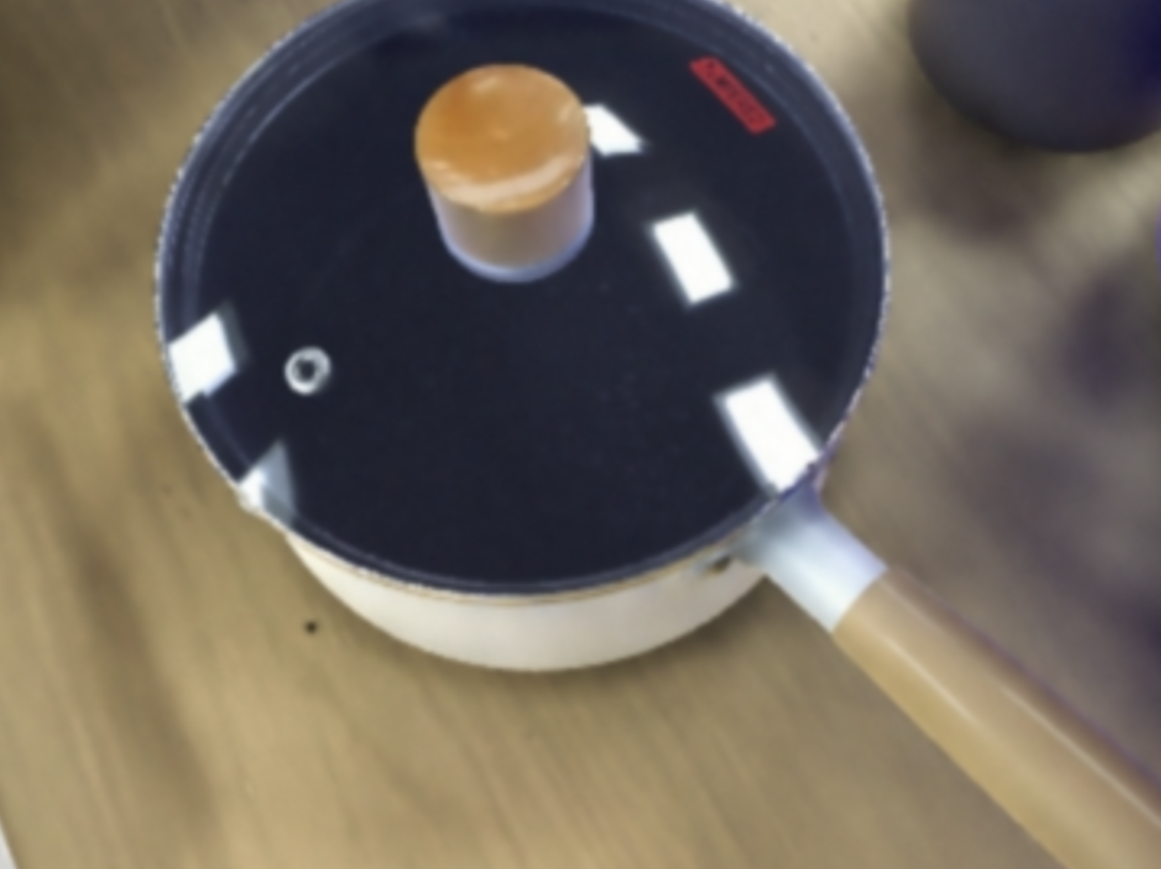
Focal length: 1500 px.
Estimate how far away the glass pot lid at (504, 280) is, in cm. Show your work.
Real size ≈ 17.0 cm
Edges: (152, 280), (888, 280)
Apparent size = 888 − 152 = 736 px
Distance = focal length × real size / apparent size = 1500 × 17.0 / 736 = 34.6 cm
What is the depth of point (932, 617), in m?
0.316
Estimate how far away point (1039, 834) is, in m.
0.301
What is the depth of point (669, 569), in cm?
31.5
